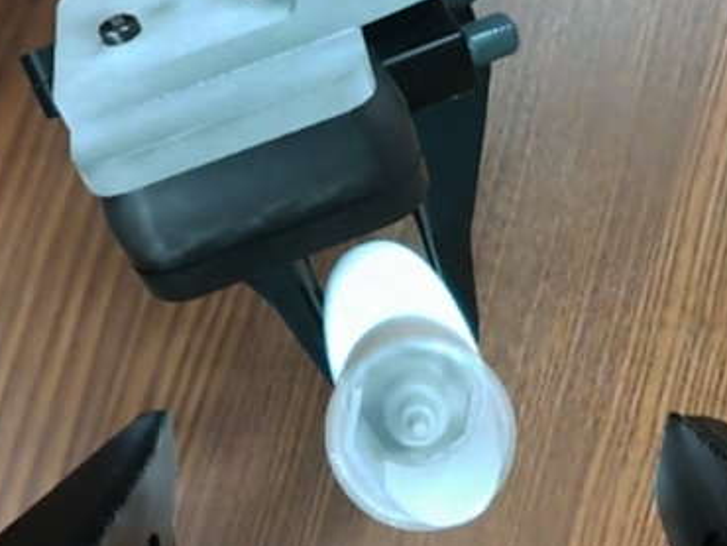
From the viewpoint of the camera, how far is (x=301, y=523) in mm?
279

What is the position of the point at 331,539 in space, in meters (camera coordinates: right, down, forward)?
(-0.011, 0.086, 0.280)

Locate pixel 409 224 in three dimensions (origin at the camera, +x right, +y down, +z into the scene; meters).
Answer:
(0.015, -0.017, 0.272)

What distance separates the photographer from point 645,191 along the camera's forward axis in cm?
27.1

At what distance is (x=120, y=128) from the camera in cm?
9.9

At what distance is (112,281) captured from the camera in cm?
27.3

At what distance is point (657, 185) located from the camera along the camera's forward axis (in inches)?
10.65

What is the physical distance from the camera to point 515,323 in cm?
27.4

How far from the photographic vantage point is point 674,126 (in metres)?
0.269

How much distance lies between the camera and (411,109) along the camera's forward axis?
109 mm

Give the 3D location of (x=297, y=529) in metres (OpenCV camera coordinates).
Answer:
(-0.022, 0.083, 0.280)

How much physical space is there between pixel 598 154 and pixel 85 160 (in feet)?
0.681

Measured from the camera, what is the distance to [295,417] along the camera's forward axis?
0.277 m
